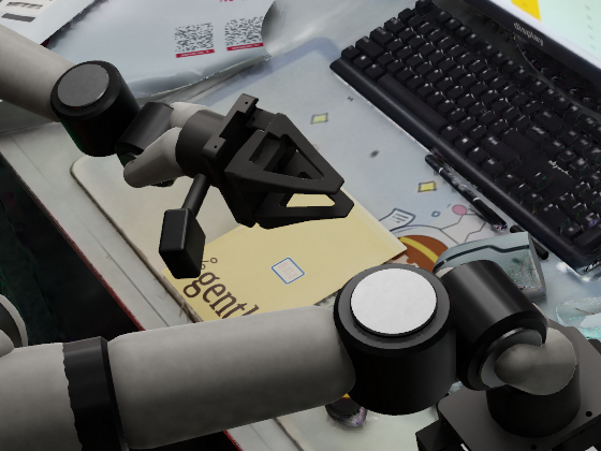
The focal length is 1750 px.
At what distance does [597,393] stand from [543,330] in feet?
0.35

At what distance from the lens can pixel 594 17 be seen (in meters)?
1.62

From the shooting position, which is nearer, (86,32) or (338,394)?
(338,394)

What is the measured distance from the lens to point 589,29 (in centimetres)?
163.9

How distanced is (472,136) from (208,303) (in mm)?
315

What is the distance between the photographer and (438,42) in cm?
186.7

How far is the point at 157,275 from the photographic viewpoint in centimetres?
173.0

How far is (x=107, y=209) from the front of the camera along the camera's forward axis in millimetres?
1820

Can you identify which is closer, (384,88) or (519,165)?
(519,165)

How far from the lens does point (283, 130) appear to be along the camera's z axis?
1.38 meters

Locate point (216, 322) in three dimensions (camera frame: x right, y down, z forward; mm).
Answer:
(-44, 51, 915)

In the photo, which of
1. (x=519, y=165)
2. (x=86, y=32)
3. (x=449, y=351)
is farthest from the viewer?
(x=86, y=32)

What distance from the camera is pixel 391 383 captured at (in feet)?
2.97

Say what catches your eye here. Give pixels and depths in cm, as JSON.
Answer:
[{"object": "black keyboard", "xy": [435, 88], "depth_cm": 182.3}]

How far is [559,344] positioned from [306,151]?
43.5cm

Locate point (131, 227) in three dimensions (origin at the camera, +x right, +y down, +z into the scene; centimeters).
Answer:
(-17.1, 0.2, 179.2)

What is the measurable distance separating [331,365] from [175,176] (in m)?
0.56

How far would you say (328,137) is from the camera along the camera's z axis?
1825 mm
